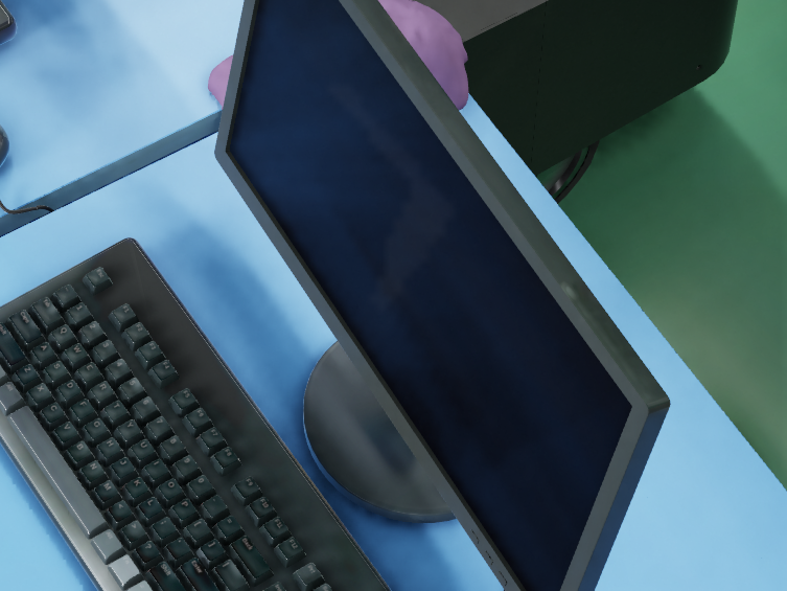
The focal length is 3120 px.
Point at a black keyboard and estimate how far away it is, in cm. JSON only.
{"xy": [160, 479], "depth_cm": 217.6}
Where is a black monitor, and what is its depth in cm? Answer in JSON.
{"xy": [450, 378], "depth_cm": 205.4}
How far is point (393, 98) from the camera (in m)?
2.004
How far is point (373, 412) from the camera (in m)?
2.215
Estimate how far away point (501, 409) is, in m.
2.004
